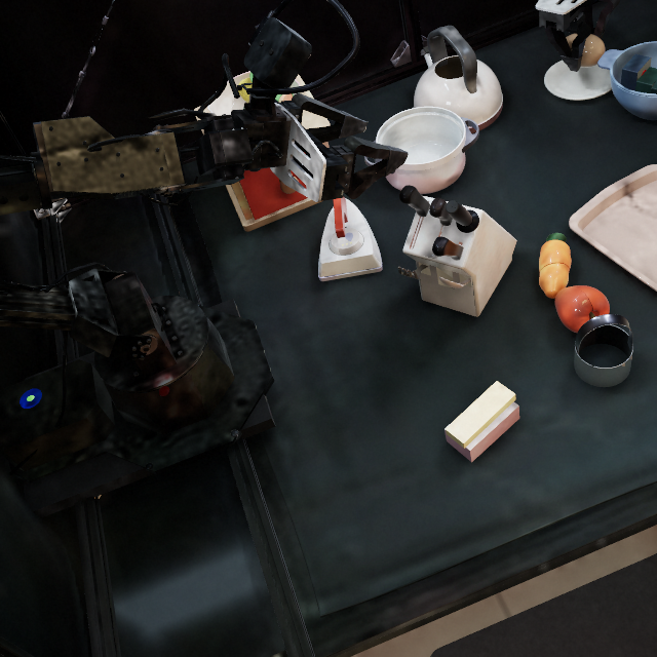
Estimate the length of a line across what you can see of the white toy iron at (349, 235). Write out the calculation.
Physical size ≈ 6.3 cm
Opposite edges: (321, 241), (372, 232)
Size in the image = √((372 − 321)² + (241 − 232)²) = 52 px
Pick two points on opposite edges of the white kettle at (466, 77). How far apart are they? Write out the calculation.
Physical size ≈ 11.3 cm
Opposite edges: (427, 64), (500, 90)
Size in the image = √((500 − 427)² + (90 − 64)²) = 77 px
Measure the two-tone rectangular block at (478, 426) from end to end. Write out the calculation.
Physical size ≈ 8.0 cm
Opposite edges: (455, 448), (515, 393)
Size in the image = √((515 − 455)² + (448 − 393)²) = 81 px
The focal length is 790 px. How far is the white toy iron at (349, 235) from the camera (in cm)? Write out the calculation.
Depth = focal length × physical size / size in the image = 790 × 6.3 / 52 = 95.7 cm
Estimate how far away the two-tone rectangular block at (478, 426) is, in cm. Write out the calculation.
Depth = focal length × physical size / size in the image = 790 × 8.0 / 81 = 78.0 cm
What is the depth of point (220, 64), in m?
1.105
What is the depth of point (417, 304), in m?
0.910
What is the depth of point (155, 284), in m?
1.026
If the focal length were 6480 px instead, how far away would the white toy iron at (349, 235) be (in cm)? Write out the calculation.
Depth = focal length × physical size / size in the image = 6480 × 6.3 / 52 = 785.1 cm
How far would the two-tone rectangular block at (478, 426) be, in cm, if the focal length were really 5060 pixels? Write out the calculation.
Depth = focal length × physical size / size in the image = 5060 × 8.0 / 81 = 499.8 cm
